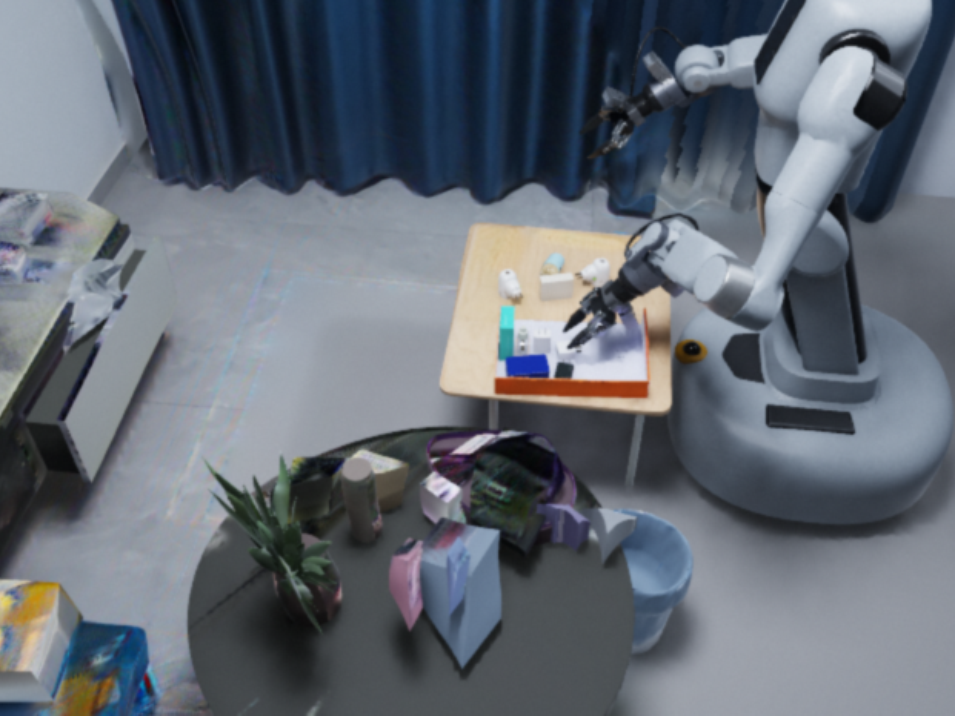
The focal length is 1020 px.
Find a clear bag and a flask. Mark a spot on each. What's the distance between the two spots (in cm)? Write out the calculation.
Clear bag: at (102, 292), depth: about 217.0 cm
Flask: at (369, 520), depth: about 165.6 cm
Offset across the image: about 75.0 cm
Depth offset = 217.0 - 165.6 = 51.4 cm
Distance = sqrt(offset across the image^2 + depth offset^2) = sqrt(75.0^2 + 51.4^2) = 90.9 cm
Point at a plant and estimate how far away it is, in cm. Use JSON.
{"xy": [271, 527], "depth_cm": 140.1}
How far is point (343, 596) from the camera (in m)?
1.630
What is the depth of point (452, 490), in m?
1.668
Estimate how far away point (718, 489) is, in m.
2.195
